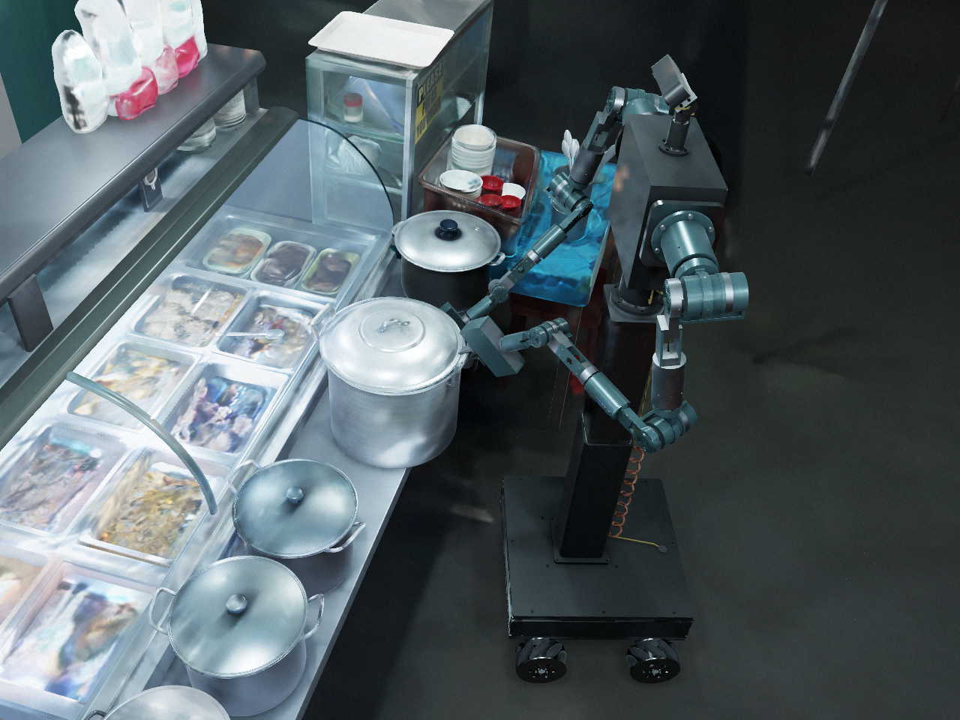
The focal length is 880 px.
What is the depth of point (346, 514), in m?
1.993
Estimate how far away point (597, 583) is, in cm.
274.4
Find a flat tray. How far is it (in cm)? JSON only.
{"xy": [346, 37], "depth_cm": 282.0}
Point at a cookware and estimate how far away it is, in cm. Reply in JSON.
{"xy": [265, 514], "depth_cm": 196.3}
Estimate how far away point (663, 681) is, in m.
2.773
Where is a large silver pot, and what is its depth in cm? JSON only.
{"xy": [406, 433], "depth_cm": 227.3}
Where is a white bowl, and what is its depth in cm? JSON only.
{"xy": [483, 135], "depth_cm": 314.8}
